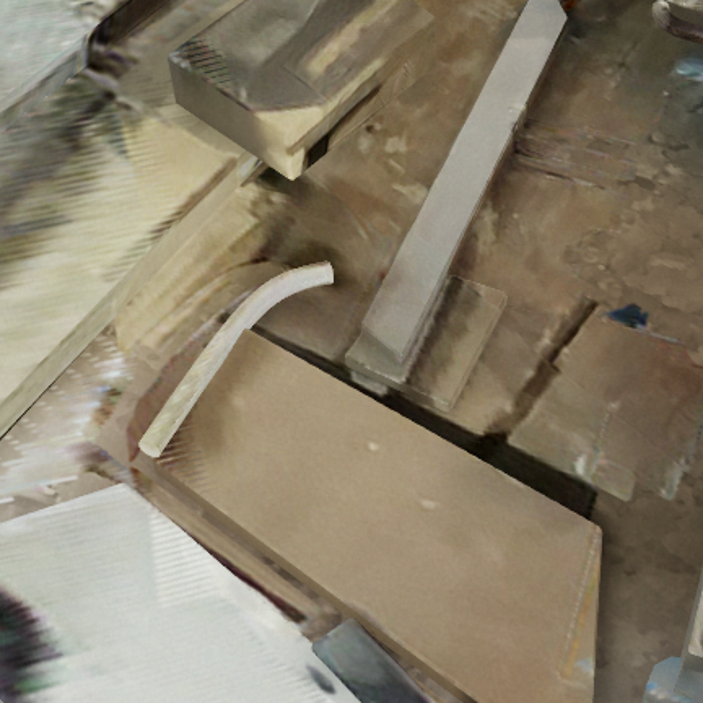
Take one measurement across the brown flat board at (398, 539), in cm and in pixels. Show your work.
Real span ~ 17.1 cm
Edges: (183, 418), (595, 650)
Span in the image = sqrt((595 - 183)**2 + (650 - 418)**2) = 473 px
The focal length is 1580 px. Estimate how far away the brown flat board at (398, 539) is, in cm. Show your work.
Distance = focal length * real span / span in the image = 1580 * 17.1 / 473 = 57.1 cm
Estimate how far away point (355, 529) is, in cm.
55.4
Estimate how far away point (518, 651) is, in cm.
52.7
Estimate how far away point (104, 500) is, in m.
0.570
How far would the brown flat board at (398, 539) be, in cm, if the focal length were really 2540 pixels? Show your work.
Distance = focal length * real span / span in the image = 2540 * 17.1 / 473 = 91.8 cm
